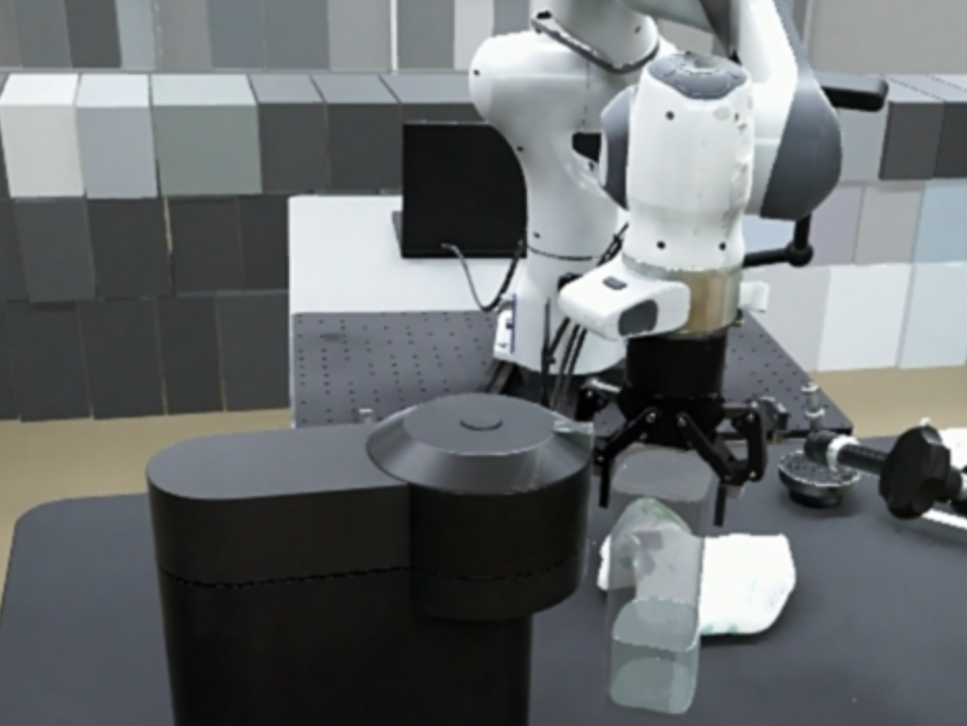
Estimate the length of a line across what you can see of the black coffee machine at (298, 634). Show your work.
Physical size: about 25.7 cm
Opposite edges: (161, 605), (530, 685)
Size in the image = sqrt((530 - 161)^2 + (685 - 605)^2) = 378 px
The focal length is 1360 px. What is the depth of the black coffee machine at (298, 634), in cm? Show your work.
Distance = focal length * physical size / size in the image = 1360 * 25.7 / 378 = 92.5 cm
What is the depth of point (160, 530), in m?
0.851
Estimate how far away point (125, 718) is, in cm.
111.0
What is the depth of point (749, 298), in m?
1.052
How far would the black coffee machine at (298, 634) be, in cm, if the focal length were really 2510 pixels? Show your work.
Distance = focal length * physical size / size in the image = 2510 * 25.7 / 378 = 170.7 cm
